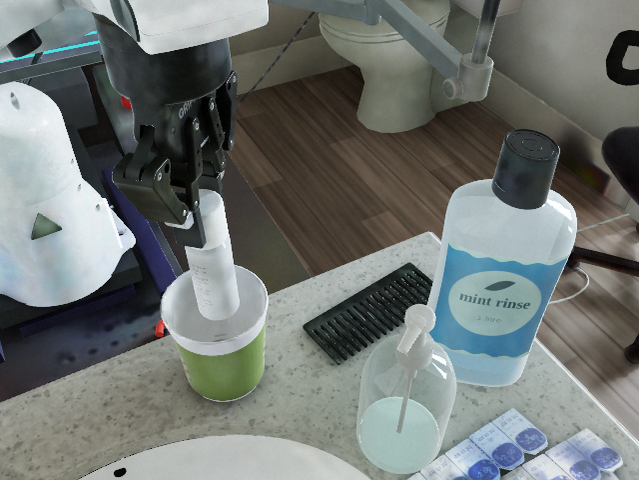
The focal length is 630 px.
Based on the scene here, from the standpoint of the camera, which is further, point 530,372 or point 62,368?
point 62,368

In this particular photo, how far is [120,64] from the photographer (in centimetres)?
35.4

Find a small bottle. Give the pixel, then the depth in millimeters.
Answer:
(215, 287), 504 millimeters

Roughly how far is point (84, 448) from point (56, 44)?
37.0 cm

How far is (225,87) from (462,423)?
0.368 metres

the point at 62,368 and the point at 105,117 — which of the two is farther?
the point at 105,117

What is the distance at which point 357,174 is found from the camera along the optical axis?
2325 millimetres

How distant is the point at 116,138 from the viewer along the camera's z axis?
109.7 cm

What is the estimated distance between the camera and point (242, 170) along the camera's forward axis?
2331 millimetres

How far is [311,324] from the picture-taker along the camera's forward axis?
0.656 meters

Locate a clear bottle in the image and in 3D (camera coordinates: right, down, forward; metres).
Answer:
[418,370], at (0.075, 0.098, 0.471)

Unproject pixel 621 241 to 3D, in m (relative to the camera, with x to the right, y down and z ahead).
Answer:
(1.011, 0.005, 2.086)

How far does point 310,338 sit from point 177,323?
0.145m

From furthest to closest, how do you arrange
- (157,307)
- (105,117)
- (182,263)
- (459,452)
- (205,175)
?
(105,117) → (182,263) → (157,307) → (459,452) → (205,175)

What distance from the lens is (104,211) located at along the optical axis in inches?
29.76

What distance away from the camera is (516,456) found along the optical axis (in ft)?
1.780

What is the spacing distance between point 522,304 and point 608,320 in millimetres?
1501

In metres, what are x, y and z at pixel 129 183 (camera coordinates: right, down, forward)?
(-0.111, -0.033, 0.370)

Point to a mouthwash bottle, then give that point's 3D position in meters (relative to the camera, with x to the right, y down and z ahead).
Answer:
[487,244], at (0.129, 0.003, 0.481)

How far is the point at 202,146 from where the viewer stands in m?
0.444
